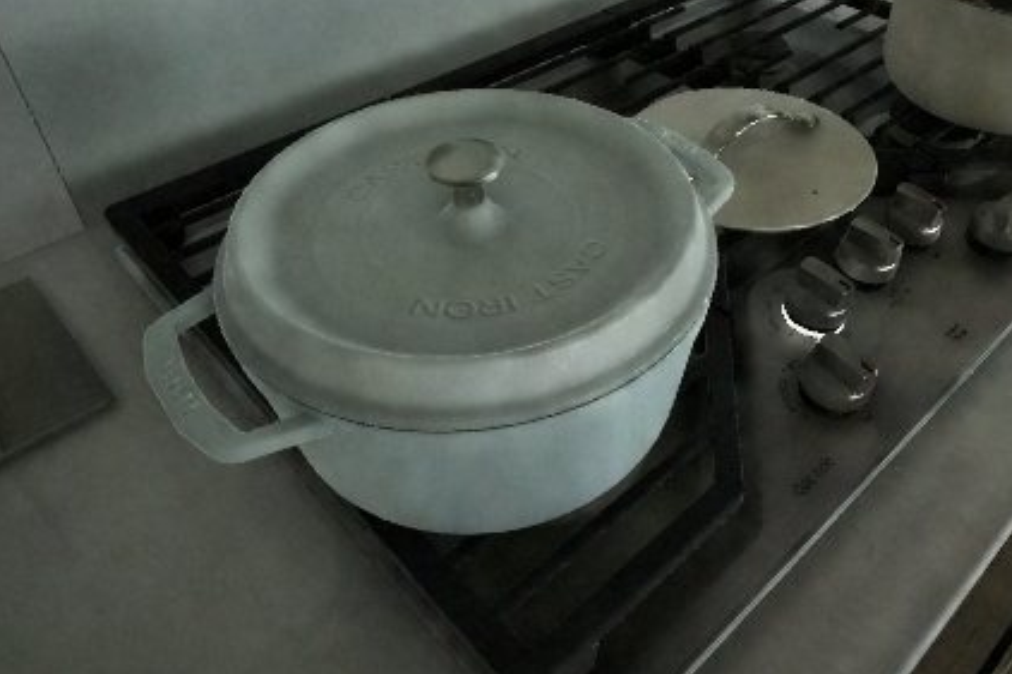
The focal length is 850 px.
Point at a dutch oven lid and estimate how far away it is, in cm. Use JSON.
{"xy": [581, 243], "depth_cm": 40.6}
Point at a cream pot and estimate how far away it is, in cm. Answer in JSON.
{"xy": [965, 49], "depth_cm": 66.0}
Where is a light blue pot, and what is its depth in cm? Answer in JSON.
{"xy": [375, 461], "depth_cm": 35.8}
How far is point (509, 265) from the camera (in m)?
0.39
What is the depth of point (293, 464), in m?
0.50
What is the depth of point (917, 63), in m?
0.70
